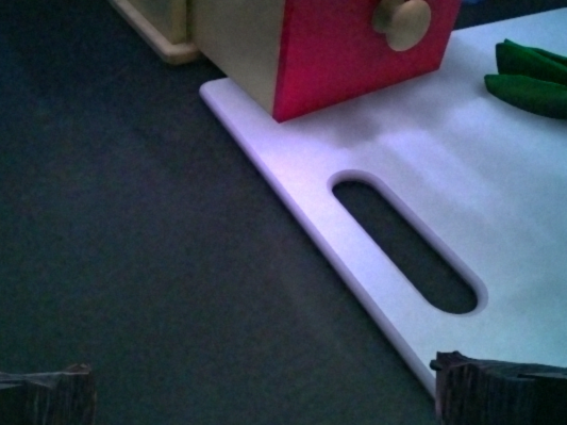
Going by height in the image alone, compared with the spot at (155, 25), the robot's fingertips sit lower.
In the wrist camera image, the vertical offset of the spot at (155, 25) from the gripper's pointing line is 0.098 meters up.
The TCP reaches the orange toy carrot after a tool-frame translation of 0.145 meters right, 0.067 meters up and 0.207 meters forward.
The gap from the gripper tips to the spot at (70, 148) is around 0.195 meters.
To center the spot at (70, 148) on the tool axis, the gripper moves 0.081 meters left and 0.031 meters up.
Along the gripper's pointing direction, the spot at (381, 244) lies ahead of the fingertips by 0.128 meters.
